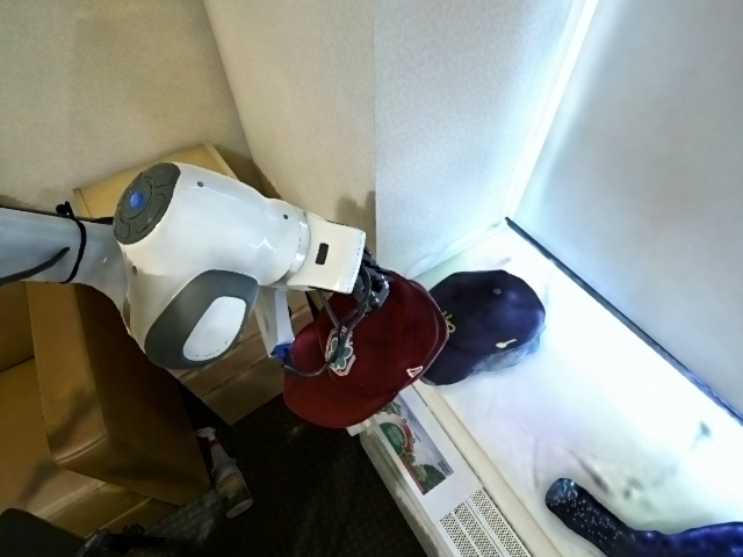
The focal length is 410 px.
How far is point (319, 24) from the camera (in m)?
0.53
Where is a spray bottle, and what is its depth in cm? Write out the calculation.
Pixel: (224, 480)
Endpoints: (207, 427), (241, 512)
Size in the image = sqrt((241 - 207)^2 + (512 - 427)^2) = 92 px
Physical size: about 30.0 cm
Distance from the camera = focal length * physical size / size in the image = 410 * 30.0 / 92 = 133.7 cm
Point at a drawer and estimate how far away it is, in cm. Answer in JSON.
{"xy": [238, 392], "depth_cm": 126.6}
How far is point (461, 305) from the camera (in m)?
0.73
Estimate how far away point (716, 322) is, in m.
0.61
